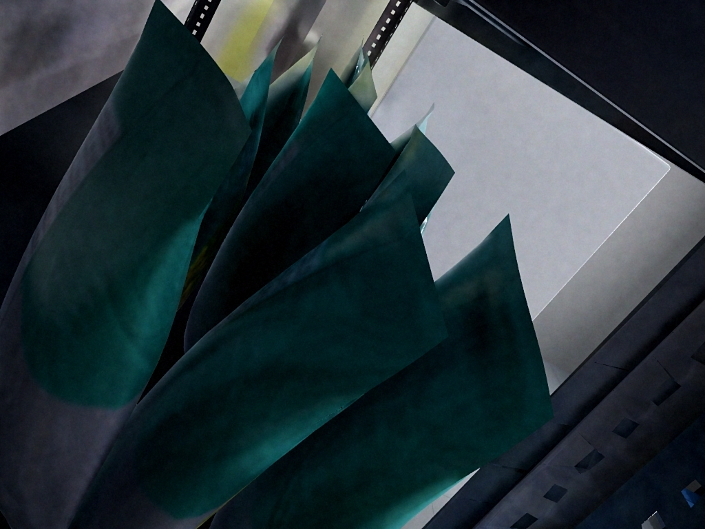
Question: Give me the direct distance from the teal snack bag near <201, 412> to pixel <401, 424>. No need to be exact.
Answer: Approximately 0.09 m

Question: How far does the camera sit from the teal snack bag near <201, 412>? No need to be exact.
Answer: Approximately 0.25 m

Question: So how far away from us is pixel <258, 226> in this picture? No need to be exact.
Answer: Approximately 0.40 m

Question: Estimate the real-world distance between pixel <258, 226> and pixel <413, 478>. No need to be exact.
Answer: Approximately 0.24 m

